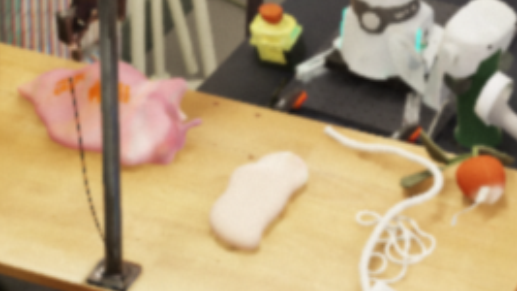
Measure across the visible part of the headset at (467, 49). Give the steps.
Actual span ≈ 21.4 cm
Opposite edges: (402, 77), (514, 30)
Span in the image = √((514 - 402)² + (77 - 30)²) = 121 px
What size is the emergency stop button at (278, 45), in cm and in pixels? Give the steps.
Actual span ≈ 11.7 cm
Opposite edges: (278, 6), (278, 69)
Span in the image = 69 - 6 = 63 px
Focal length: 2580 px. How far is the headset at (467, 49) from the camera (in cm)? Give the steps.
Distance from the camera = focal length × actual span / span in the image = 2580 × 21.4 / 121 = 456.3 cm
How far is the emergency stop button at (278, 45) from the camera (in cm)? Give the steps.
Distance from the camera = focal length × actual span / span in the image = 2580 × 11.7 / 63 = 479.1 cm
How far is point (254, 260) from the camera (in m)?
4.113
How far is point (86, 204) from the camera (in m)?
4.251
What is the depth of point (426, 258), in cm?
411.1
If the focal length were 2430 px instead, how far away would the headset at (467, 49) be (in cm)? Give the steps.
Distance from the camera = focal length × actual span / span in the image = 2430 × 21.4 / 121 = 429.8 cm
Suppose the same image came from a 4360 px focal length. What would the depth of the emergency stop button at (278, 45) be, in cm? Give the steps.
Distance from the camera = focal length × actual span / span in the image = 4360 × 11.7 / 63 = 809.7 cm
